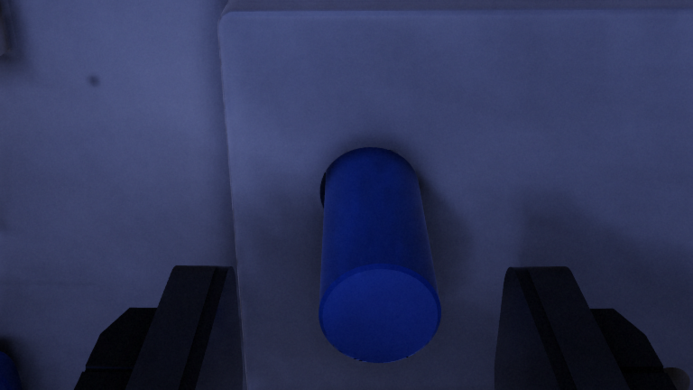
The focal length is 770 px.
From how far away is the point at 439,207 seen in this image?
5.28 inches

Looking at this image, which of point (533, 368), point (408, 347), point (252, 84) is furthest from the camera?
point (252, 84)

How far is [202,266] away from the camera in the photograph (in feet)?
0.30

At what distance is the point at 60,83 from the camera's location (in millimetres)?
138

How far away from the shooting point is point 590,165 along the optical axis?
13.0 cm

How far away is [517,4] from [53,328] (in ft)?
0.37

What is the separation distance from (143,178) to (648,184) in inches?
3.59

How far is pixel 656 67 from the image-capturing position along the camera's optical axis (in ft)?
0.40

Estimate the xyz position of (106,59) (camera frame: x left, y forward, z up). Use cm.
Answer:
(4.2, 13.6, 2.4)

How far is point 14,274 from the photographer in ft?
0.51

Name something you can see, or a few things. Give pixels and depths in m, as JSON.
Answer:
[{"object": "blue peg", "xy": [369, 274], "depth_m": 0.098}]

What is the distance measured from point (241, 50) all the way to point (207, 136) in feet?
0.09

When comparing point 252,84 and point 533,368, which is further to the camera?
point 252,84

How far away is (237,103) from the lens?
125mm

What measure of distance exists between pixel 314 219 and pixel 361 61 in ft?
0.10

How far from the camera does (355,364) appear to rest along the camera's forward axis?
0.15 meters

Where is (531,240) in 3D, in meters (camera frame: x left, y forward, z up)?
(-0.033, 0.137, -0.008)

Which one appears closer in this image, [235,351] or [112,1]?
[235,351]
